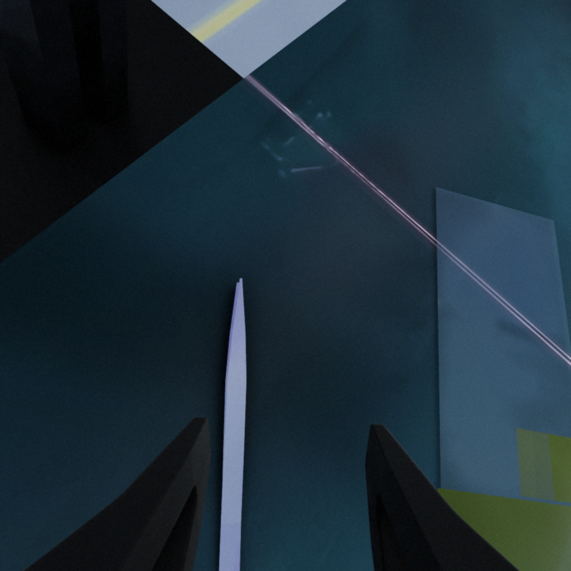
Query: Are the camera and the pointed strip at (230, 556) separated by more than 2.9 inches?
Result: yes
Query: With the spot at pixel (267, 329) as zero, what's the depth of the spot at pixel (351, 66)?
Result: 3.1 inches
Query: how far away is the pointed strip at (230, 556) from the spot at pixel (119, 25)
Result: 26.7 inches
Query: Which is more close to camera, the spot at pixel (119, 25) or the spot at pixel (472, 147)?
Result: the spot at pixel (472, 147)
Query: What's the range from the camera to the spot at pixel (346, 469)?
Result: 7.9 inches
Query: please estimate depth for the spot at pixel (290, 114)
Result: 10.2 inches
